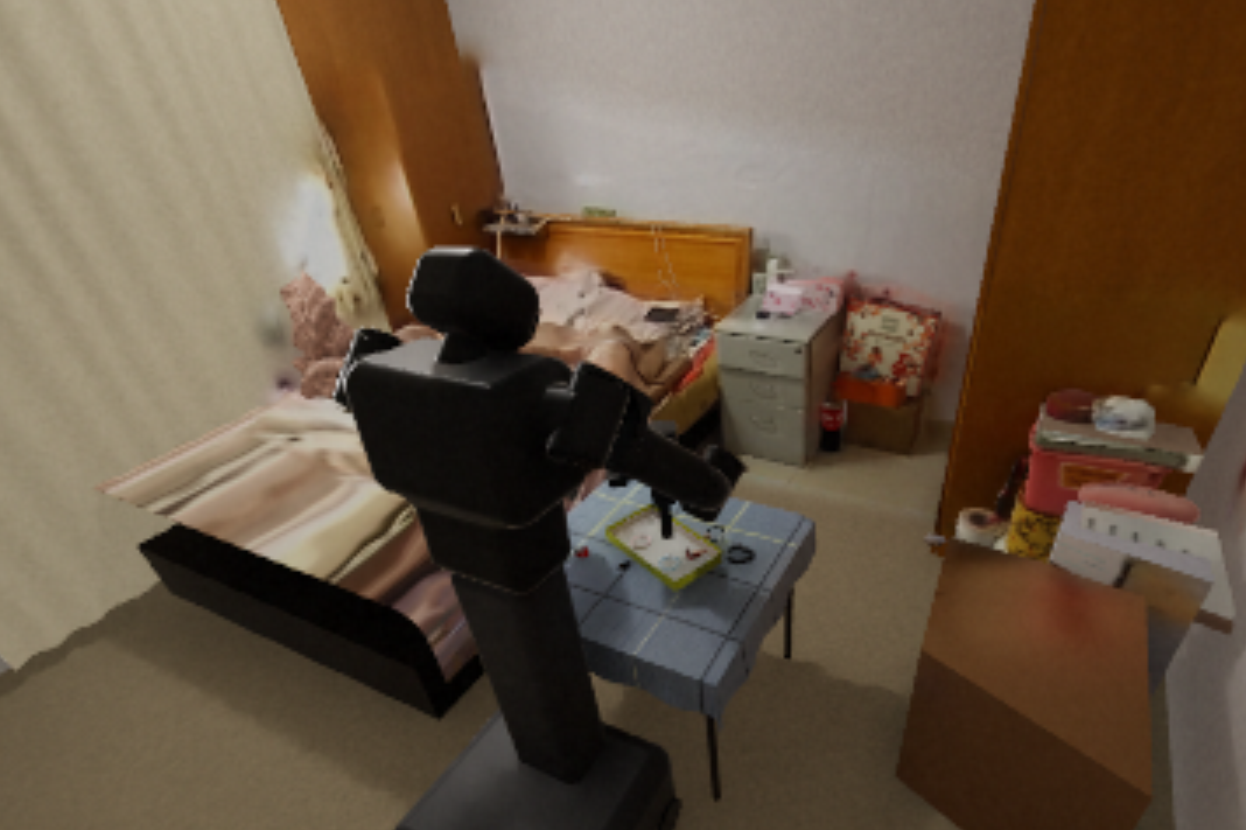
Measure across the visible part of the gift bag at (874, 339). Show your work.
Real size: about 37.2 cm
Edges: (843, 331), (930, 354)
Size in pixels = sqrt((930 - 843)^2 + (354 - 331)^2) = 90 px
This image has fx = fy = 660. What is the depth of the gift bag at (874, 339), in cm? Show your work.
Depth = focal length * real size / size in pixels = 660 * 37.2 / 90 = 272.8 cm
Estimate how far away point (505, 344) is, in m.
0.997
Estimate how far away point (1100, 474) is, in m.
1.714
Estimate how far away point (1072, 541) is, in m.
1.542
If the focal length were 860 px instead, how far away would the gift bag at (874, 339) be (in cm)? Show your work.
Depth = focal length * real size / size in pixels = 860 * 37.2 / 90 = 355.5 cm
